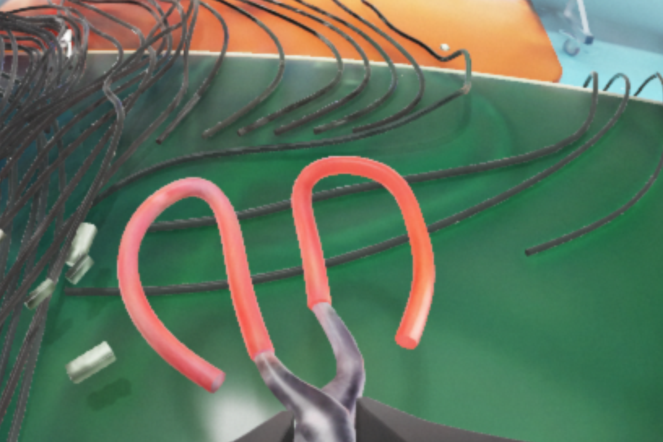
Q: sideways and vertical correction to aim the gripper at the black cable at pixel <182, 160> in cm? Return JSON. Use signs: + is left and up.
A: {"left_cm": 6.6, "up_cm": 5.5}
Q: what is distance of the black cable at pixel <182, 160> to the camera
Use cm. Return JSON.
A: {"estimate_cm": 23.8}
